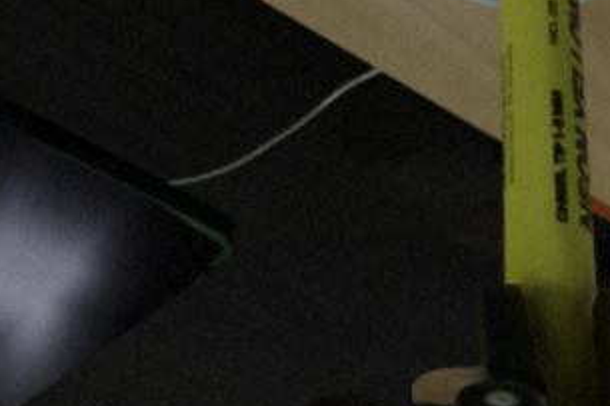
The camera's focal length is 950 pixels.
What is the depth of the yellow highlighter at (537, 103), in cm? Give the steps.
Physical span ~ 1.7 cm
Edges: (502, 104), (585, 102)
Apparent span = sqrt((585 - 502)**2 + (104 - 102)**2) = 83 px
Depth = focal length * physical span / apparent span = 950 * 1.7 / 83 = 19.5 cm
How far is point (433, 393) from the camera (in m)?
0.136
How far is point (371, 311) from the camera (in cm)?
205.0
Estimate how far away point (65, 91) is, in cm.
154.3
